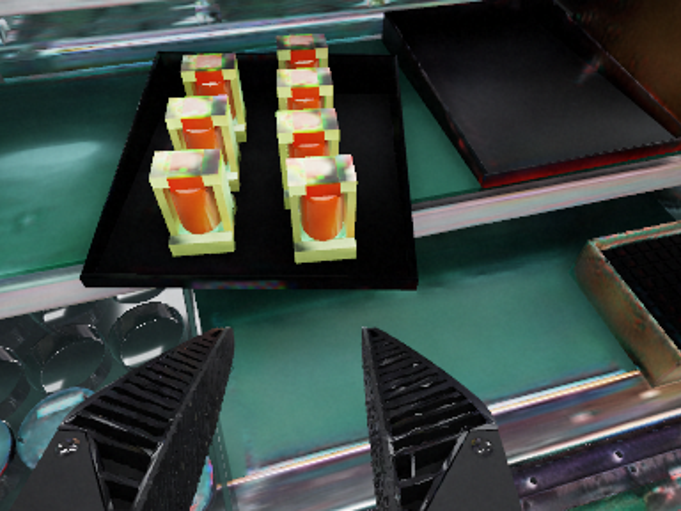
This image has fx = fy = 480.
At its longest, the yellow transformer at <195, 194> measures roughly 0.05 m.
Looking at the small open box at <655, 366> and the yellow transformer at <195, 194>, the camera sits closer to the yellow transformer.
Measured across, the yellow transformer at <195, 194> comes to 0.04 m.
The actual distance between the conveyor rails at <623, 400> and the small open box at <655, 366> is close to 0.04 m.
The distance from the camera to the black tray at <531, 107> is 0.35 m.
